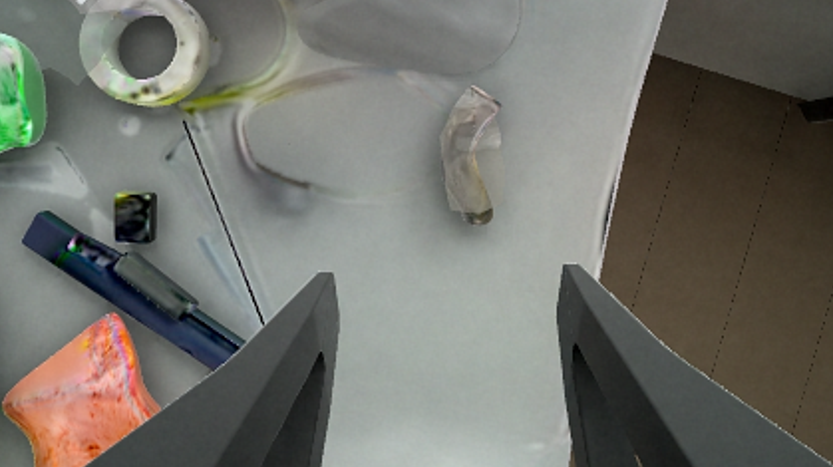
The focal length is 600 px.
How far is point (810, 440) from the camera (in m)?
0.99
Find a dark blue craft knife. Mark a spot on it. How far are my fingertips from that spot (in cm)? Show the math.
Where the fingertips would meet: at (447, 293), depth ≈ 11.6 cm
Dark blue craft knife: at (56, 243), depth ≈ 21.0 cm
Ahead = object depth - fingertip depth = 21.0 - 11.6 = 9.4 cm
Right of the fingertips ≈ -14.0 cm
Down from the fingertips ≈ 0.2 cm
Distance = √(ahead² + right² + down²) = √(9.4² + (-14.0)² + 0.2²) = 16.9 cm
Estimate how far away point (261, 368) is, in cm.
7.9
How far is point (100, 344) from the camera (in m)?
0.21
